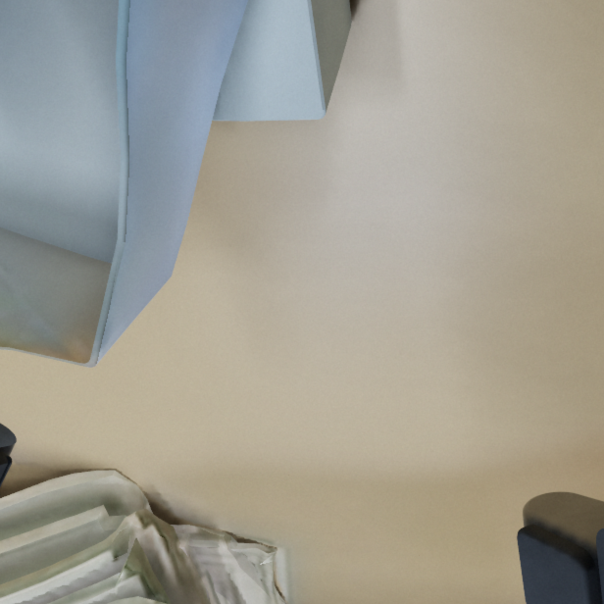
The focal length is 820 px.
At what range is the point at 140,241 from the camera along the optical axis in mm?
173

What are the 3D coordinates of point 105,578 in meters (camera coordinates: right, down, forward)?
(-0.094, 0.132, 0.379)

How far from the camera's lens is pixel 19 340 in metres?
0.190

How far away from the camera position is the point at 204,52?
162 millimetres

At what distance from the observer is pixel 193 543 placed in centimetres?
39.6

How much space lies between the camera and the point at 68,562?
0.360m

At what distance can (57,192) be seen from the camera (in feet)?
0.663

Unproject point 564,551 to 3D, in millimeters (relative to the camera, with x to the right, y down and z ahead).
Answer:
(47, 45, 144)

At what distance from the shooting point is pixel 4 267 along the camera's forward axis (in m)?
0.205

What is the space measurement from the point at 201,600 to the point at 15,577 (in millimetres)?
94

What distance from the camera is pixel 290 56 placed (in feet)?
0.575

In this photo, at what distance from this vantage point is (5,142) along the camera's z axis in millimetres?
195

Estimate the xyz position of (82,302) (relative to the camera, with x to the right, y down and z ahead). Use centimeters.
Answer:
(-5.5, 0.0, 20.3)

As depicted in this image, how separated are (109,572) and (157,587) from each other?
2.4 cm
